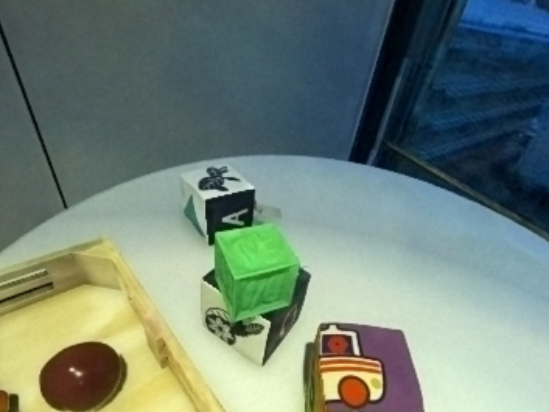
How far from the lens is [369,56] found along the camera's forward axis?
3.493ft

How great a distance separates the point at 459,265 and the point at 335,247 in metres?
0.202

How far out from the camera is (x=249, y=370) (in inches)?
11.51

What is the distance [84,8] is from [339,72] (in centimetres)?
69.1

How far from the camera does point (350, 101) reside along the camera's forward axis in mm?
1130

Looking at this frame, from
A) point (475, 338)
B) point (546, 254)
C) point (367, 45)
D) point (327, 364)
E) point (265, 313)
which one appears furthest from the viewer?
point (367, 45)

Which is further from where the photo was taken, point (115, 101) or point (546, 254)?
point (115, 101)

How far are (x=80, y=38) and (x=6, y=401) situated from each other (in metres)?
0.697

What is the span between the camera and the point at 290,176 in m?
0.633

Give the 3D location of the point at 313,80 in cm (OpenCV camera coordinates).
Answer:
(13.0, -38.9, 101.1)

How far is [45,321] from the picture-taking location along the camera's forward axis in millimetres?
316

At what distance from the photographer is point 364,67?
3.541 feet

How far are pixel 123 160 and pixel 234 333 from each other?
717 millimetres

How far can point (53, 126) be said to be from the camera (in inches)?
29.80

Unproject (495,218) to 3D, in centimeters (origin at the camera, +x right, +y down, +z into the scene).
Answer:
(45.0, 2.7, 59.5)

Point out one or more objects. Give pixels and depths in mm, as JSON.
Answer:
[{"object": "dark red toy plum", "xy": [78, 372], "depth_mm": 234}, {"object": "green block", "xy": [255, 255], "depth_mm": 243}, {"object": "picture block", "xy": [380, 384], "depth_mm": 208}, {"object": "black white block", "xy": [257, 335], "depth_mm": 269}]

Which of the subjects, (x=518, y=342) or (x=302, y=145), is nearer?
(x=518, y=342)

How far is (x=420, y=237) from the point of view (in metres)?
0.512
